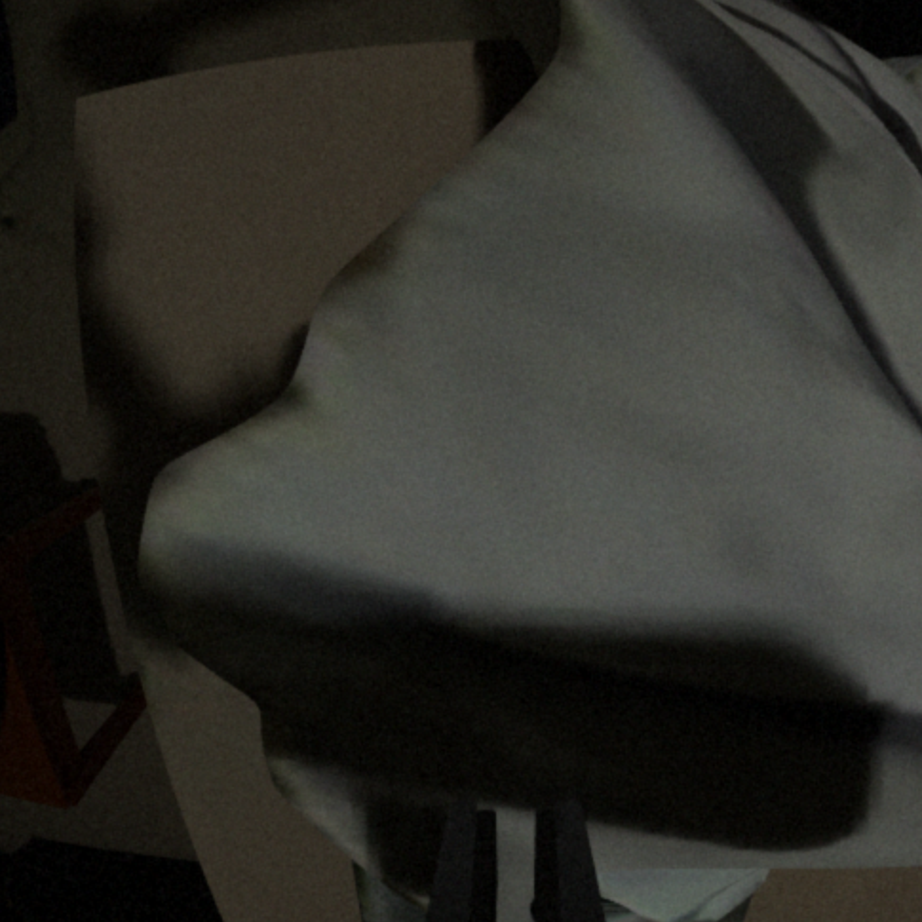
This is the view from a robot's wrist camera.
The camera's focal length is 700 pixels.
If the jaws kept going straight ahead, would they pass within 0.05 metres of pixel (x=390, y=797)? True or false?
Answer: True.
In the direction the gripper is pointing, how far off is pixel (x=390, y=797)?
Answer: 0.037 metres.
Gripper needs to face pixel (x=367, y=915). What's the shift across and up/down?
Answer: Left by 0.059 metres / down by 0.142 metres.
gripper to pixel (x=793, y=645): go left or go right?
Answer: Right.
how far forward must the claw go to be level with pixel (x=793, y=645)
Answer: 0.010 metres.
My hand camera: how far up or down to pixel (x=793, y=645) from my aim?
Answer: Up by 0.032 metres.
